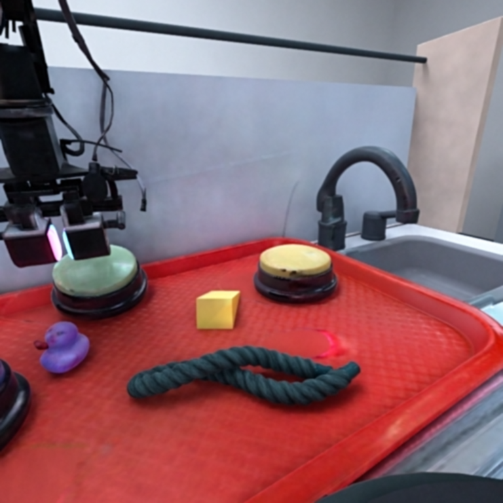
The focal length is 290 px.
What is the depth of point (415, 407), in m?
0.149
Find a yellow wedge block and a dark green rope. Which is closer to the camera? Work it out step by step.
Yellow wedge block: pixel (211, 314), depth ≈ 24.8 cm
Dark green rope: pixel (208, 369), depth ≈ 17.8 cm
Comparison: 17.8 < 24.8
Answer: dark green rope
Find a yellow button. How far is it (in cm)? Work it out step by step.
Pixel: (290, 279)
Edges: (254, 274), (335, 274)
Apparent size = 335 − 254 = 81 px
True size ≈ 8.4 cm
Depth = focal length × true size ÷ apparent size = 290 × 8.4 ÷ 81 = 30.1 cm
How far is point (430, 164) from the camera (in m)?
0.494
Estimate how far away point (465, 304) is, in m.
0.238
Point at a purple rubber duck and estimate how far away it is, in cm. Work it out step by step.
Pixel: (61, 334)
Edges: (46, 331), (76, 365)
Apparent size = √((76 − 46)² + (365 − 331)²) = 45 px
True size ≈ 3.1 cm
Depth = focal length × true size ÷ apparent size = 290 × 3.1 ÷ 45 = 20.0 cm
